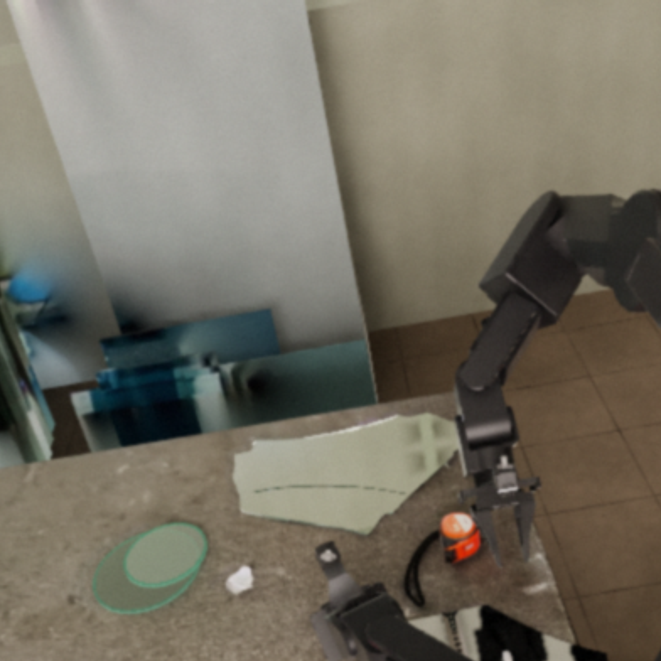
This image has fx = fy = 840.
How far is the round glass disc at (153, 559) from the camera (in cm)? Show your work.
Actual size ~ 12.8 cm
Opposite edges: (126, 574), (203, 535)
Apparent size = sqrt((203 - 126)**2 + (574 - 535)**2) = 86 px
Depth = focal length * actual size / apparent size = 840 * 12.8 / 86 = 125.0 cm
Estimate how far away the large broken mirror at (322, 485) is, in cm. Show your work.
Actual size ~ 34.4 cm
Opposite edges: (239, 501), (444, 464)
Apparent size = sqrt((444 - 239)**2 + (501 - 464)**2) = 208 px
Depth = focal length * actual size / apparent size = 840 * 34.4 / 208 = 138.9 cm
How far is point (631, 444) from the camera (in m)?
2.492
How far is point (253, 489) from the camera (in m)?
1.398
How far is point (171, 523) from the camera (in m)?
1.367
